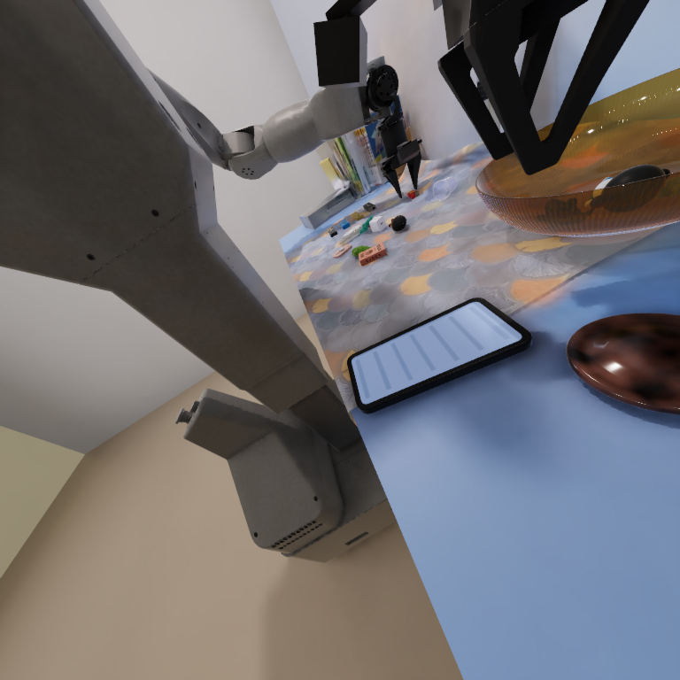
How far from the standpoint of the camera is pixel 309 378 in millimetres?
526

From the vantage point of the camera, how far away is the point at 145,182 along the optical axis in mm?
277

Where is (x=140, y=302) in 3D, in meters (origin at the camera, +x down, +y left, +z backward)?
(-0.057, 0.301, -0.340)

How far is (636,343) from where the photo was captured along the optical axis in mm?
147

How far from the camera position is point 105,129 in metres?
0.247

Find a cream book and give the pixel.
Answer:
[340,173]

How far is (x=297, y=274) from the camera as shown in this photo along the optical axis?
620 millimetres

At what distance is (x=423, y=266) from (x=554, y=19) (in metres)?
0.258

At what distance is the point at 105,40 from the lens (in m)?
0.220

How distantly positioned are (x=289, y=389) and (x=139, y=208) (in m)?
0.393

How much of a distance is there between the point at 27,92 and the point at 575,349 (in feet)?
1.780

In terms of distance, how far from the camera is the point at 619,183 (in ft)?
0.738

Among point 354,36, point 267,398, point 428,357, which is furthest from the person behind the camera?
point 267,398

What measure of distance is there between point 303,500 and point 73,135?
0.732 meters

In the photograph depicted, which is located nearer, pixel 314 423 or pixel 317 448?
pixel 314 423

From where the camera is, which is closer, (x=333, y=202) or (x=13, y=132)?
(x=13, y=132)

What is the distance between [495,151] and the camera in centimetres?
17.4

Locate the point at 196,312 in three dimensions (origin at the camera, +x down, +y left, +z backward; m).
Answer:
(-0.046, 0.236, -0.370)

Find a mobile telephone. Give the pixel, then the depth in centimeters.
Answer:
[384, 363], 24.2 centimeters
